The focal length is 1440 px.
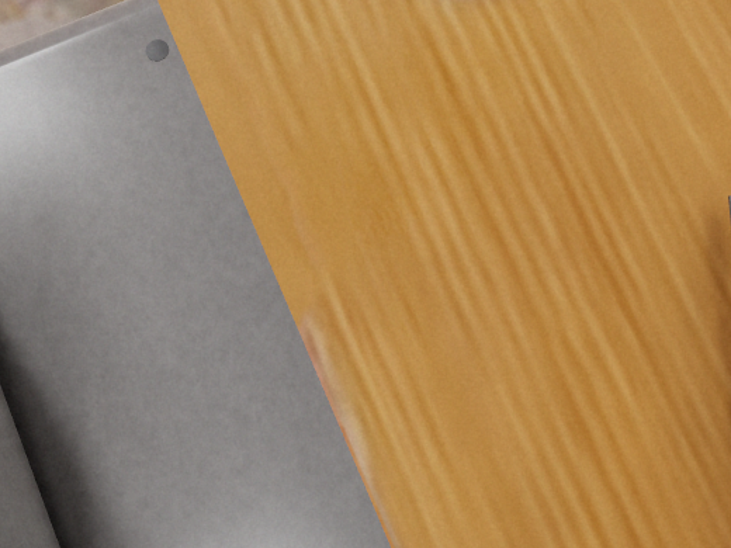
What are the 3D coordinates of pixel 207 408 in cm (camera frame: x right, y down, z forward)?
(-7.3, 6.3, 68.5)

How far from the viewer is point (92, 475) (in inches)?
26.77

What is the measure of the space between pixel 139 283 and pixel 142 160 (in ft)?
0.207

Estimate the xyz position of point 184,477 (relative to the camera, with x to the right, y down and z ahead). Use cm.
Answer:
(-8.2, 9.3, 67.6)

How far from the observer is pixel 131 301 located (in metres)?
0.703

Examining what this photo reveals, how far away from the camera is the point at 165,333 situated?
69.7 cm

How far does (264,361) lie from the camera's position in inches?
27.13

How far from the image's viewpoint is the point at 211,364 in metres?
0.691

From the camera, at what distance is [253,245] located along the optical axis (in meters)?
0.707

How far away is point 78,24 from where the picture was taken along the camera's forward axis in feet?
2.476

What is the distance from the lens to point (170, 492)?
2.213ft

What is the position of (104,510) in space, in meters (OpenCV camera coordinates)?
(-0.118, 0.108, 0.675)

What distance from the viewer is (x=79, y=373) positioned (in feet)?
2.280
